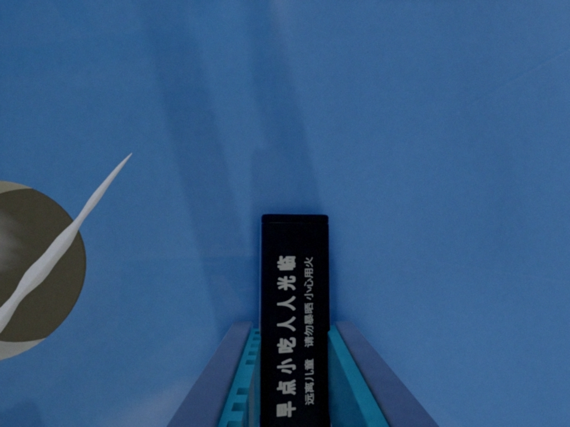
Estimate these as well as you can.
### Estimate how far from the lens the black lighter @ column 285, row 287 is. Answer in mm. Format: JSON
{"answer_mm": 68}

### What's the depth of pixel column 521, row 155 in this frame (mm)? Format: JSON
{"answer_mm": 101}

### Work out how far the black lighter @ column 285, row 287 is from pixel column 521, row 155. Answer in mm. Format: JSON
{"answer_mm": 112}

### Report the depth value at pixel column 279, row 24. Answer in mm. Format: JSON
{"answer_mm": 87}

